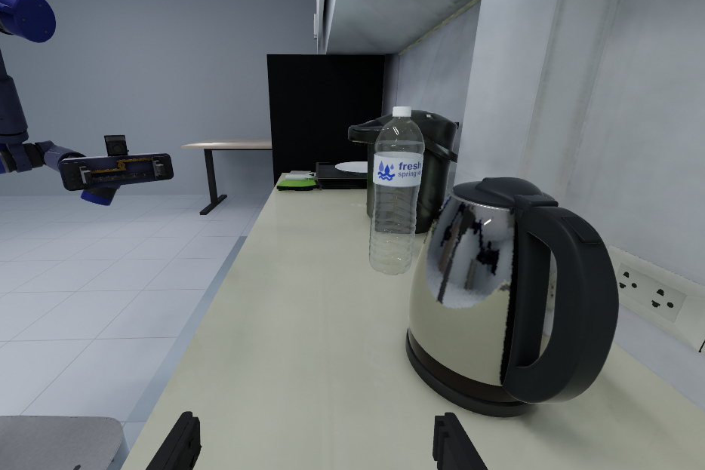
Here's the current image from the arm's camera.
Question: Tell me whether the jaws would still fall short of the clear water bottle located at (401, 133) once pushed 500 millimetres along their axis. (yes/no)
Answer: no

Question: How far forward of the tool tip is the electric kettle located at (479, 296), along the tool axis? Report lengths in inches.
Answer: roughly 7 inches

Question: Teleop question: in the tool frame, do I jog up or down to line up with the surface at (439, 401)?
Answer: down

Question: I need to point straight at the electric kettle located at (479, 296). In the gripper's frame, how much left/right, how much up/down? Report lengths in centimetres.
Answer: right by 15 centimetres; down by 3 centimetres

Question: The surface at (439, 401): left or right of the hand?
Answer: right

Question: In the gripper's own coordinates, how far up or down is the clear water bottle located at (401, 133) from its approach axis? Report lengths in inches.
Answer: up by 6 inches

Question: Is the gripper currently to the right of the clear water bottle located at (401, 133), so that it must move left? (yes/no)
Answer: no

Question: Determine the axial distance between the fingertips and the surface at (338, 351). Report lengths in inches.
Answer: roughly 10 inches

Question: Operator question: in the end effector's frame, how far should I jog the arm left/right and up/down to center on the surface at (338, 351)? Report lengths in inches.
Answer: right by 1 inch; down by 6 inches

